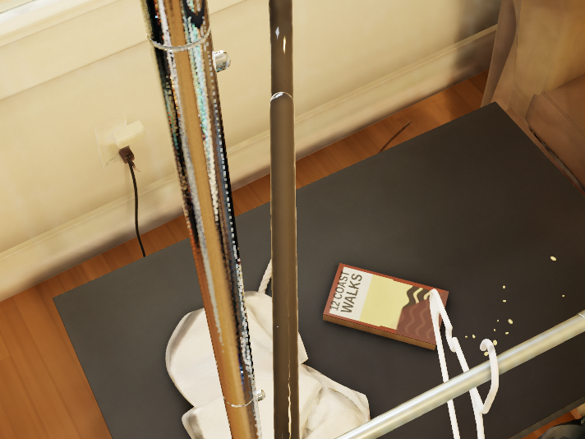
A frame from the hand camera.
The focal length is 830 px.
Between the spot at pixel (22,106) and the spot at pixel (126,433), the one that comes first in depth is the spot at pixel (126,433).
Measured from the camera, the closer of the metal clothes rack at pixel (188,100) and the white coat hanger at pixel (477,404) is the metal clothes rack.
Between the spot at pixel (172,49) and the spot at pixel (52,20), the one more in the foreground is the spot at pixel (172,49).
